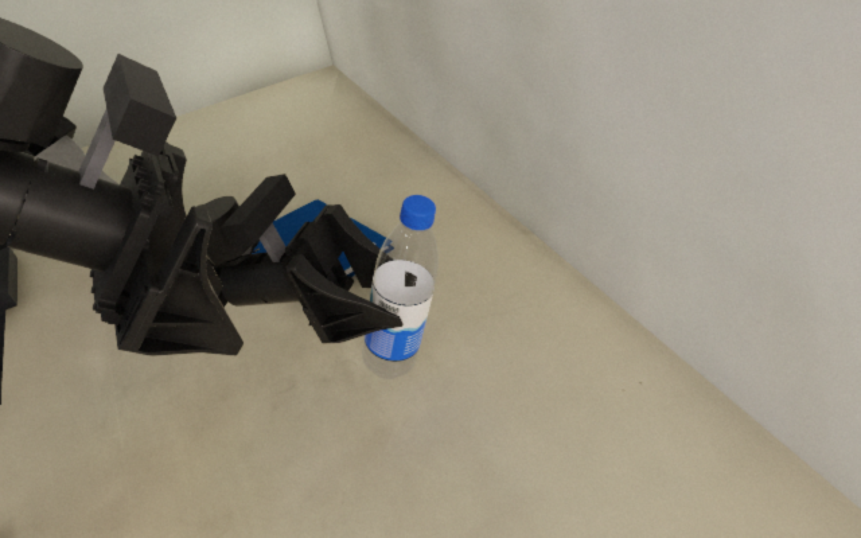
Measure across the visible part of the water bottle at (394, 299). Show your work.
True size ≈ 6.0 cm
Endpoints: (370, 294), (428, 307)
Size in the image = √((428 − 370)² + (307 − 294)²) = 59 px
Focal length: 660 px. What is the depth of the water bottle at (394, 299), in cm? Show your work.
Depth = focal length × true size / size in the image = 660 × 6.0 / 59 = 67.1 cm
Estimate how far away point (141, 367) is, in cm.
81.5
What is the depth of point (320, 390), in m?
0.74
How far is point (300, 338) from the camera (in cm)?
81.3
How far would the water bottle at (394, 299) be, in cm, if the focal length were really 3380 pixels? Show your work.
Depth = focal length × true size / size in the image = 3380 × 6.0 / 59 = 343.7 cm
